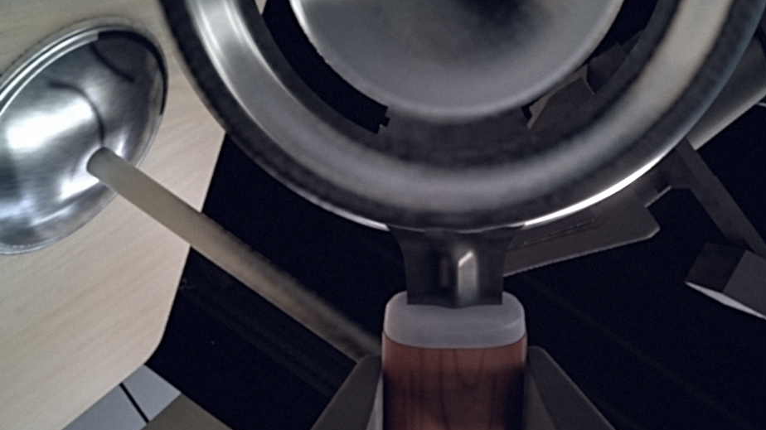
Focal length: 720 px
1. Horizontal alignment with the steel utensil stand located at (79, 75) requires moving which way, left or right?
left
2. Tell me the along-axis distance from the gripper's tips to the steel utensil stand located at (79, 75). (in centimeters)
26.1
